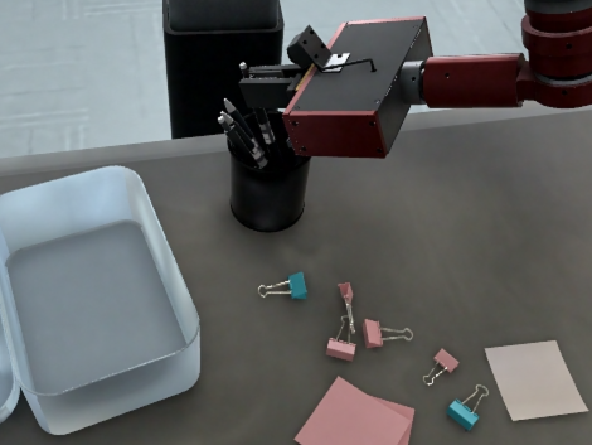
Which is farther from the spot the photo was taken from, the surface at (x=588, y=24) or the surface at (x=107, y=245)?

surface at (x=107, y=245)

Camera-to-blue binder clip seen at (x=465, y=414) range (mm)? Just the number.

652

Say how far the surface at (x=107, y=245) is from the white sticky note seen at (x=524, y=382). Give it in mm. Just the number.

427

Has the surface at (x=263, y=51) got more than 500 millimetres of space between it and the camera? Yes or no?

Yes.

In this photo, does the white sticky note seen at (x=524, y=382) lie less than 1000 millimetres from the point the shot was taken from? Yes or no?

Yes.

The surface at (x=91, y=177) from the blue binder clip seen at (x=465, y=414), distance (mm)? Just the number.

413

If I'm looking through this camera, how far away is the surface at (x=91, y=177) (mm)? Just the number.

705

